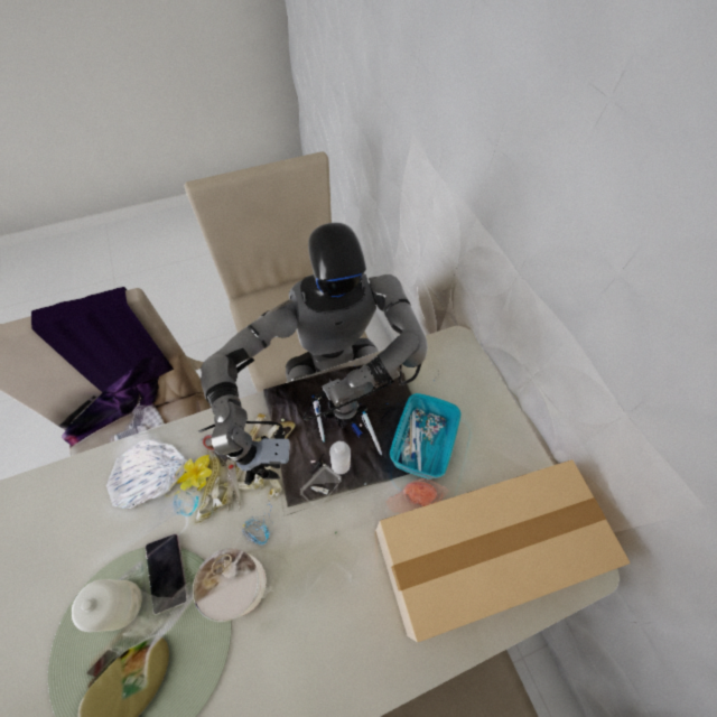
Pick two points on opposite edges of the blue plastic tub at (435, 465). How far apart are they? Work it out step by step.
Real size ≈ 14.9 cm
Edges: (397, 427), (453, 445)
Apparent size = √((453 − 397)² + (445 − 427)²) = 59 px
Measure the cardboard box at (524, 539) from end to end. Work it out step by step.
Real size ≈ 49.1 cm
Edges: (392, 583), (603, 513)
Apparent size = √((603 − 392)² + (583 − 513)²) = 222 px
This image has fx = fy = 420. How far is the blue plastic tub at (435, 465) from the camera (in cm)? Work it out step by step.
Distance = focal length × real size / apparent size = 420 × 14.9 / 59 = 106.1 cm
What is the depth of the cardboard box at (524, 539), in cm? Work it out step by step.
Distance = focal length × real size / apparent size = 420 × 49.1 / 222 = 92.9 cm
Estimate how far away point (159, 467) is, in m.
1.068
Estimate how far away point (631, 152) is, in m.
0.670
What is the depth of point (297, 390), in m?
1.219
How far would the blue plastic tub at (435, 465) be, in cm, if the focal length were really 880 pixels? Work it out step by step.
Distance = focal length × real size / apparent size = 880 × 14.9 / 59 = 222.2 cm
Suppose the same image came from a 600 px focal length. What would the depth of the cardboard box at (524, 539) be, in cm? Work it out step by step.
Distance = focal length × real size / apparent size = 600 × 49.1 / 222 = 132.7 cm
